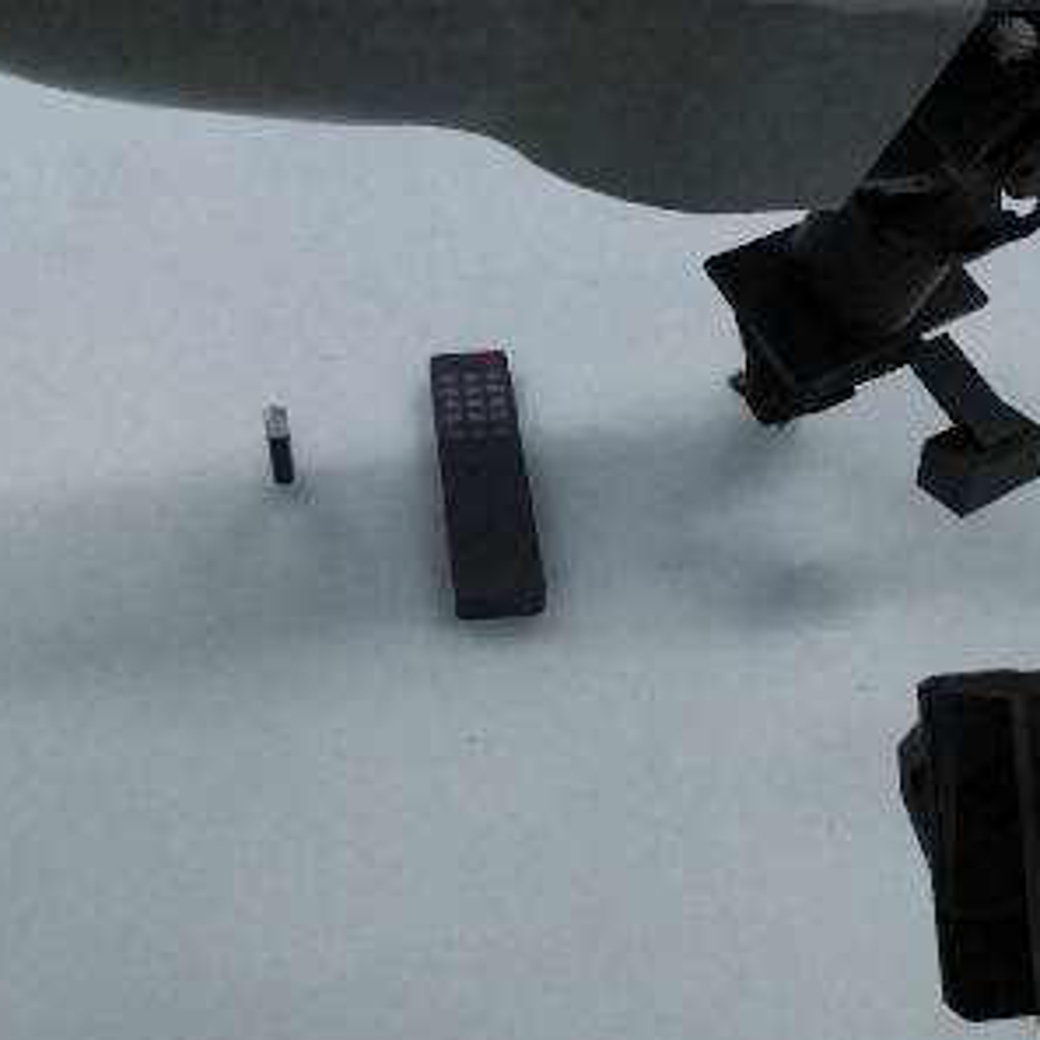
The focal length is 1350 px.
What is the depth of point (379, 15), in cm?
34.1
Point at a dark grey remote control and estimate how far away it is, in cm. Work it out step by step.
Location: (488, 502)
Endpoints: (441, 485), (528, 476)
Span in the image = √((528 − 441)² + (485 − 476)²) = 87 px
Physical span ≈ 3.8 cm
Distance from the camera = focal length × physical span ÷ span in the image = 1350 × 3.8 ÷ 87 = 59.0 cm
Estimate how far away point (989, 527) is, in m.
0.594
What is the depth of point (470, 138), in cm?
80.8
